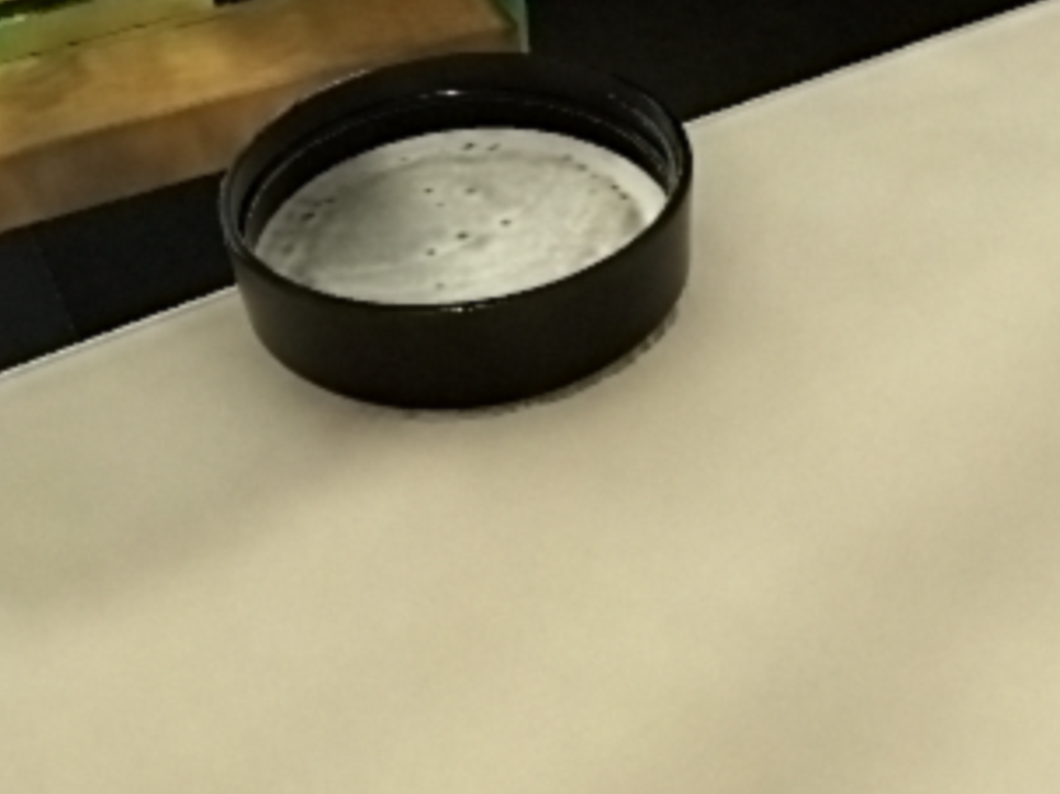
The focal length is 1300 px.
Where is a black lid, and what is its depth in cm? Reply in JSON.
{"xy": [575, 250], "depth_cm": 13.8}
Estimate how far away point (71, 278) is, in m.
1.594
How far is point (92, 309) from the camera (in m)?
1.537
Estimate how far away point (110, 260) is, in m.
1.621
